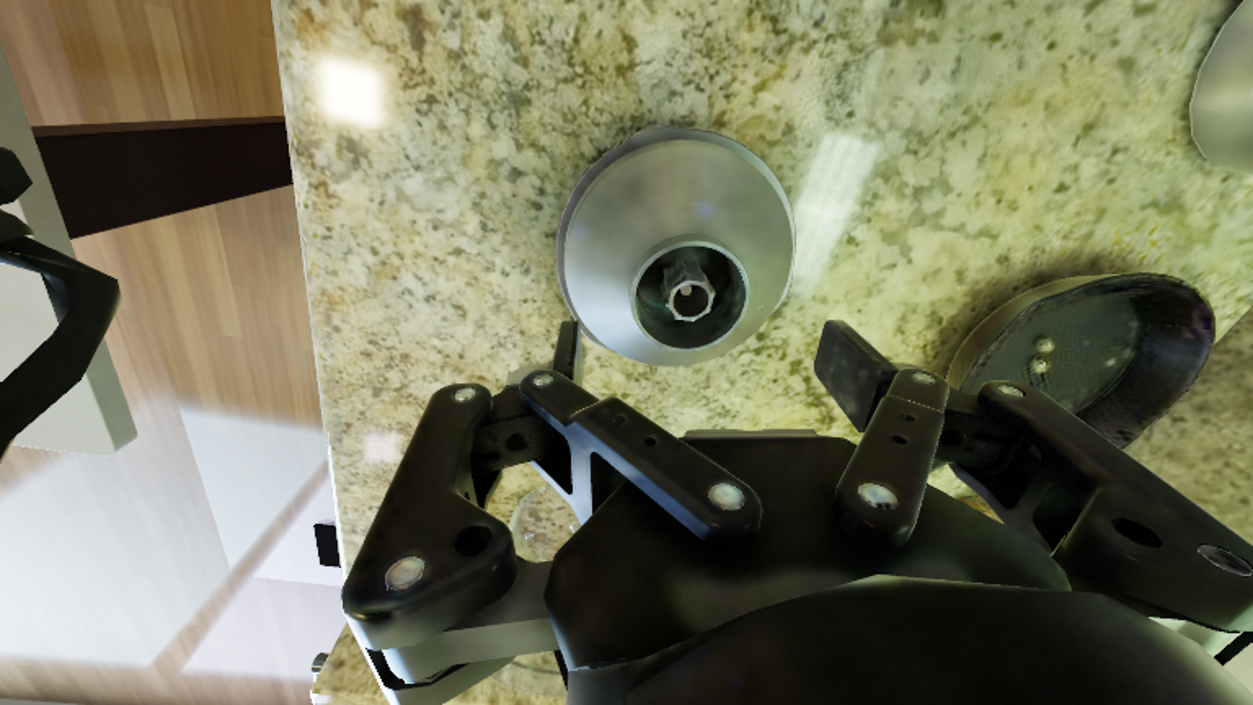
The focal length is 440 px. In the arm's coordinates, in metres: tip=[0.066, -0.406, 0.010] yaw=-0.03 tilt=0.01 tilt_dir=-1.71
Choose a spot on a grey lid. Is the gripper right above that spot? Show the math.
Grey lid: at (694, 289)
Where the gripper would land: (676, 277)
Gap right in the image ≈ 0.009 m
Gap up in the image ≈ -0.006 m
Image right, in the arm's axes = (cos(yaw), sin(yaw)) = (cos(-0.03), sin(-0.03)) = (1.000, -0.030)
Image up, in the arm's axes = (-sin(yaw), cos(yaw)) = (0.030, 1.000)
Move = gap right × image right + gap up × image up = 0.009 × (1.000, -0.030) + (-0.006) × (0.030, 1.000) = (0.009, -0.006) m
New position = tip + move = (0.066, -0.406) + (0.009, -0.006) = (0.075, -0.412) m
Length of the move = √(0.009² + (-0.006)²) = 0.011 m
Lined up (within 0.02 m)? 0.011 < 0.02, so yes
